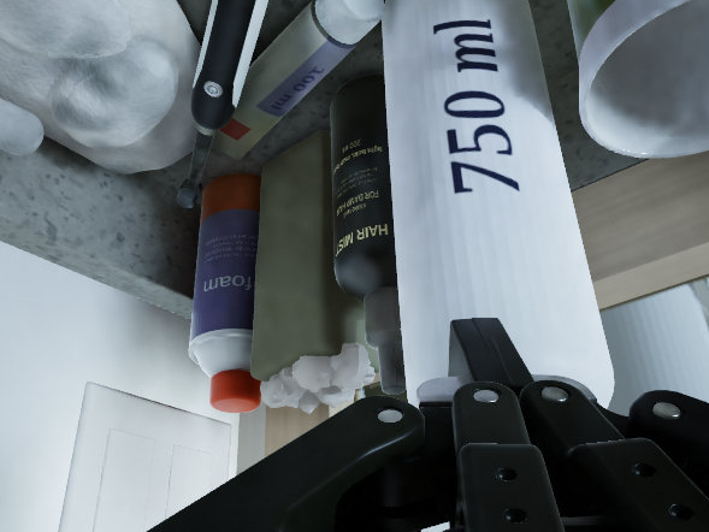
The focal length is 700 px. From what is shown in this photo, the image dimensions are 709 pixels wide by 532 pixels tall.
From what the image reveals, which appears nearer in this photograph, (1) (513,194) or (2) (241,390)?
(1) (513,194)

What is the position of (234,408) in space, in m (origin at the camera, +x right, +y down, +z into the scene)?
(-0.072, 0.086, 0.424)

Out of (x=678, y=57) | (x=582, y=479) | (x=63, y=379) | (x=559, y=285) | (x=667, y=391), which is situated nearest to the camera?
(x=582, y=479)

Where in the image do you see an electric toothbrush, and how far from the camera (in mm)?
(220,55), 352 mm

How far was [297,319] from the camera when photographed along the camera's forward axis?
0.379 metres

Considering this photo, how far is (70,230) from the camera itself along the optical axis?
40.9 cm

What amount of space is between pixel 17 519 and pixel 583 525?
1.108 feet

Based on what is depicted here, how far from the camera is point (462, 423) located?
0.117 m

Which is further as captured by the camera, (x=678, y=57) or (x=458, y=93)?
(x=678, y=57)

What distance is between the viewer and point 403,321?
0.850 feet

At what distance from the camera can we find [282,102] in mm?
388

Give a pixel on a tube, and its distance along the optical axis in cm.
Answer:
[302,40], 34.6 cm

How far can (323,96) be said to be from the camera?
1.367ft

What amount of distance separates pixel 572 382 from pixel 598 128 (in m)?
0.181

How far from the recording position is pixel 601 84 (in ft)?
1.003

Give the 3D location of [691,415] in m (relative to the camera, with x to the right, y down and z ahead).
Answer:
(0.058, 0.026, 0.120)

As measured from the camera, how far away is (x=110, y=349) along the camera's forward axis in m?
0.432

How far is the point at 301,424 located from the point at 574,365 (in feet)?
0.805

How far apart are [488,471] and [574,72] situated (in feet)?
1.165
